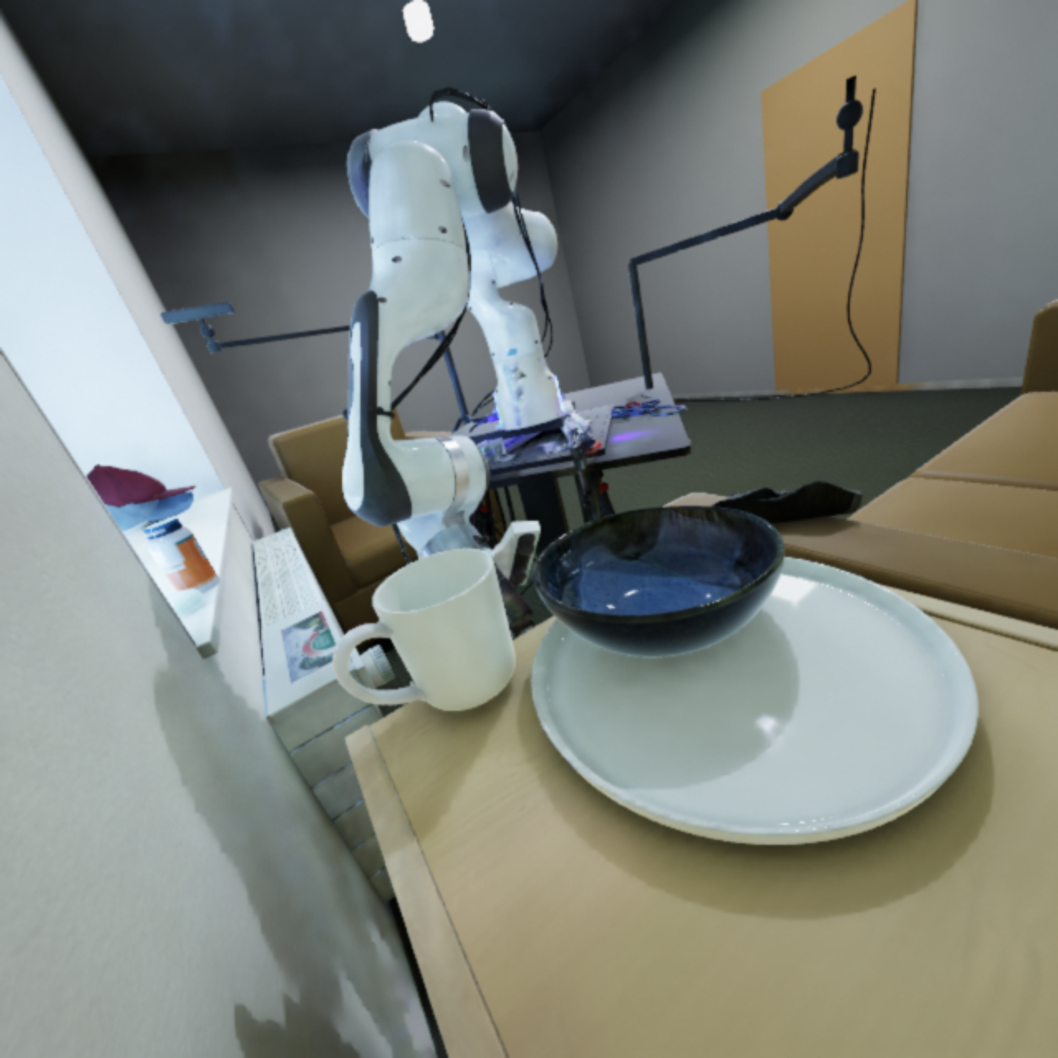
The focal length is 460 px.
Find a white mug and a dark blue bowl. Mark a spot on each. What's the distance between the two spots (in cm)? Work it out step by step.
White mug: pixel (442, 612), depth ≈ 30.3 cm
Dark blue bowl: pixel (660, 577), depth ≈ 41.7 cm
Gap in the image plane ≈ 17.7 cm
Depth gap = 41.7 - 30.3 = 11.4 cm
Distance = √(gap in the image plane² + depth gap²) = √(17.7² + 11.4²) = 21.1 cm
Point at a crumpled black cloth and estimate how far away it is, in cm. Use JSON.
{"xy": [824, 495], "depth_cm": 53.5}
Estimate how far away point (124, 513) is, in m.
1.22
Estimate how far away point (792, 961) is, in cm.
18.0
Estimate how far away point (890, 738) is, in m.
0.24
